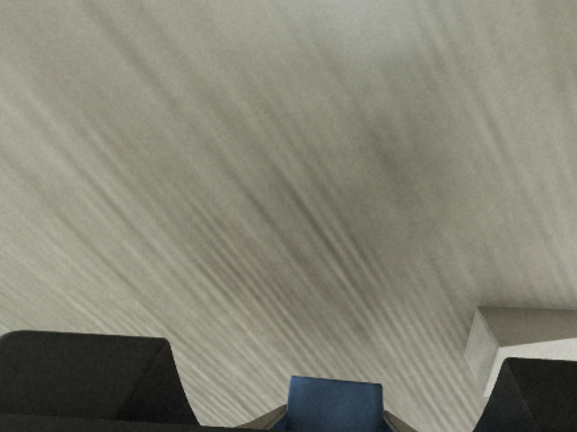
the surface at [33, 398] depth estimate (inches): 1.8
the surface at [489, 406] distance from lens (inches): 2.1
the surface at [489, 406] / the surface at [498, 349] distance (inches): 4.9
closer one (the surface at [534, 368], the surface at [519, 343]): surface at [534, 368]
proximity winner the surface at [58, 409] vs the surface at [498, 349]: surface at [58, 409]
